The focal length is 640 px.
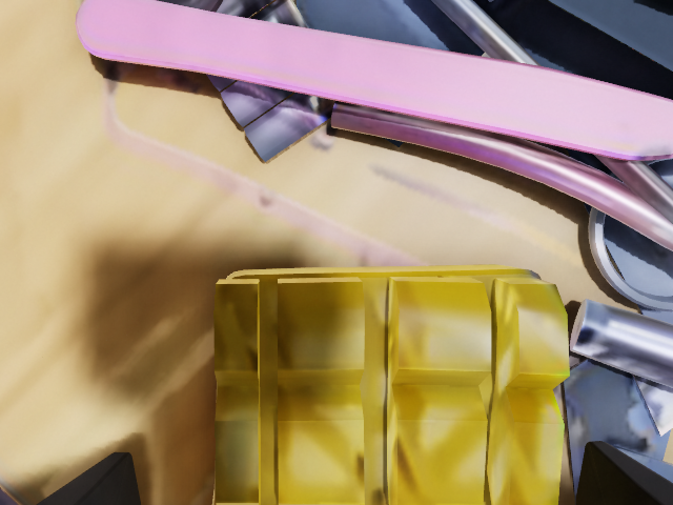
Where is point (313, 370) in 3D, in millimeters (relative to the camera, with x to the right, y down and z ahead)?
(-4, 19, 101)

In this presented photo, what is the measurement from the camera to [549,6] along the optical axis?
116 millimetres

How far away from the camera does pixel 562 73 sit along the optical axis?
10.4cm

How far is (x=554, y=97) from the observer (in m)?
0.104

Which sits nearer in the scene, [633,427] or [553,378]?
[553,378]

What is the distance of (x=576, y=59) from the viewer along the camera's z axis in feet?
0.384

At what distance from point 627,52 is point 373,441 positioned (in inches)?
3.31

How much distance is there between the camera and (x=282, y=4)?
0.371ft

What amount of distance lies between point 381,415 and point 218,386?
0.093 feet

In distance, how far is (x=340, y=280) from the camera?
10.5cm

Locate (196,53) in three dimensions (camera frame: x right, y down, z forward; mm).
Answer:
(-24, -34, 108)

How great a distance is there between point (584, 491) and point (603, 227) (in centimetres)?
4.6

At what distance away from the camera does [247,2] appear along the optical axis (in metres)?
0.112

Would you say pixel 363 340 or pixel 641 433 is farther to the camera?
pixel 641 433

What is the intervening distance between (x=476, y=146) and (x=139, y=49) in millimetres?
60

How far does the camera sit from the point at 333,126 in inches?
4.54
